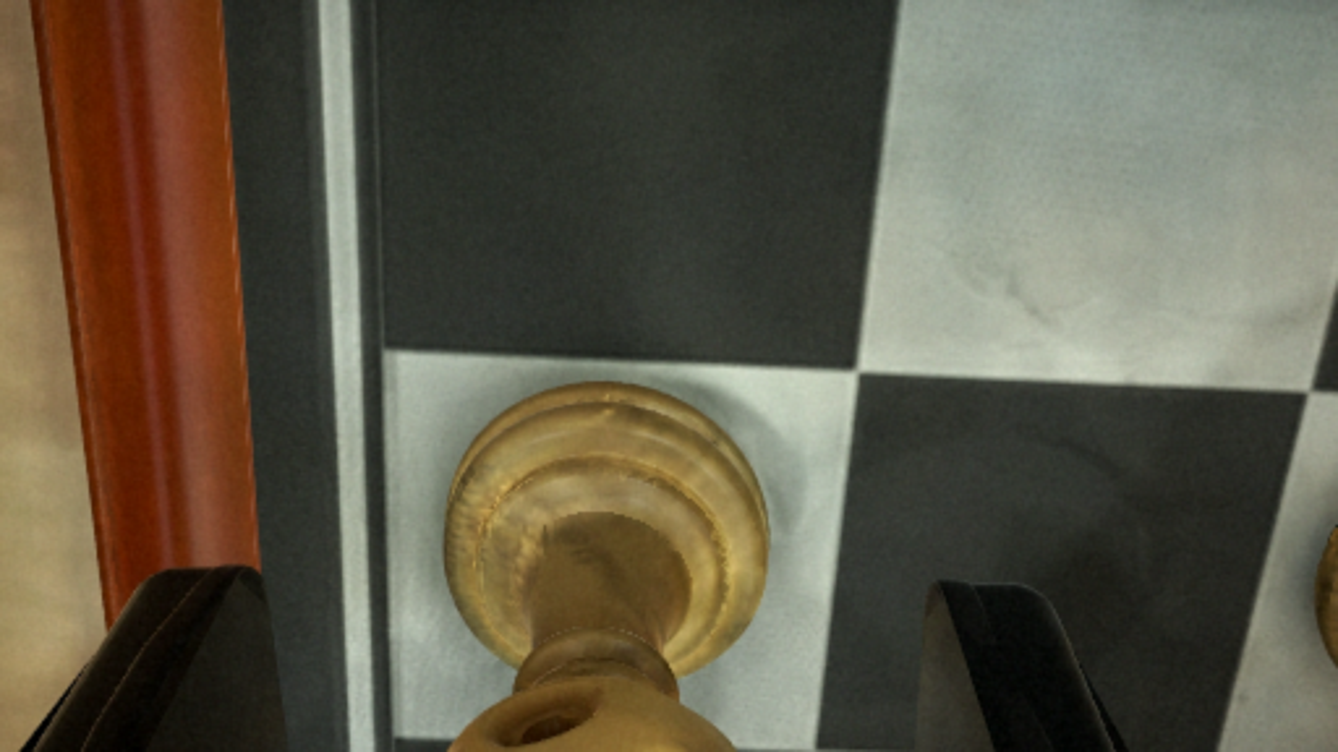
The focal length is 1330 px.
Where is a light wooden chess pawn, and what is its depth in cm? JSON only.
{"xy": [604, 612], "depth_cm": 9.7}
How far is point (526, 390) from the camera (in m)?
0.12
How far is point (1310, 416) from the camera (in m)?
0.12
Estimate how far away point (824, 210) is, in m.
0.11
